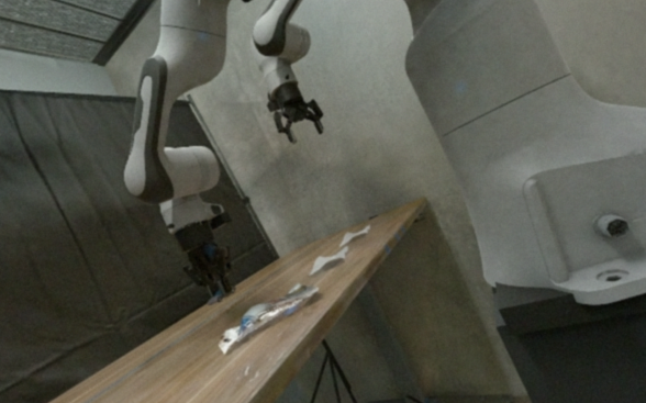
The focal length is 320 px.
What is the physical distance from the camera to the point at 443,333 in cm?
138.0

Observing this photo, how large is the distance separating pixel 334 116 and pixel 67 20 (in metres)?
1.476

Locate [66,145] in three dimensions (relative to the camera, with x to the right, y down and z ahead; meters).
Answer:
(-0.798, -0.174, 0.994)

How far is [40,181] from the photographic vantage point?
892 millimetres

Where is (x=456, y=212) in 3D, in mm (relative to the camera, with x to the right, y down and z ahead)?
(522, 43, 1267)

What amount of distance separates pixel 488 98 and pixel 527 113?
0.096 feet

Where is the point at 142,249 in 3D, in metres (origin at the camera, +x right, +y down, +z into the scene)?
(-0.594, 0.159, 1.057)

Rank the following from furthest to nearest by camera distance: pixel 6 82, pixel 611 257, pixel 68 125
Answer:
1. pixel 6 82
2. pixel 68 125
3. pixel 611 257

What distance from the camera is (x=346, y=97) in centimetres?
137.9

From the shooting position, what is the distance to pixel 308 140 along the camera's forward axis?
149.9 cm

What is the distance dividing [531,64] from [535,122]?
42 millimetres

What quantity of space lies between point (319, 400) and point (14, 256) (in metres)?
1.538

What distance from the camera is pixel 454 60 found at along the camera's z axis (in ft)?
0.817

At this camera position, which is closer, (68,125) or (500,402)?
(68,125)

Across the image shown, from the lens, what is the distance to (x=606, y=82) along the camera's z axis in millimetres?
1002

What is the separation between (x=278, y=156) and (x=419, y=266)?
0.828 meters

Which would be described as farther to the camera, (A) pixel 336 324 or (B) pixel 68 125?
(A) pixel 336 324

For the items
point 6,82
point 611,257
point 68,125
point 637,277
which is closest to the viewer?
point 637,277

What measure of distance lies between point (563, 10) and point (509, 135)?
1133 millimetres

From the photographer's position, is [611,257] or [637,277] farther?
[611,257]

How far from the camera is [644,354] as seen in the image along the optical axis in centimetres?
21.9

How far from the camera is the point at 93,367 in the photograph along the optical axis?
33.03 inches

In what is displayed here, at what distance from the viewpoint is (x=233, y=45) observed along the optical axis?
1584 millimetres
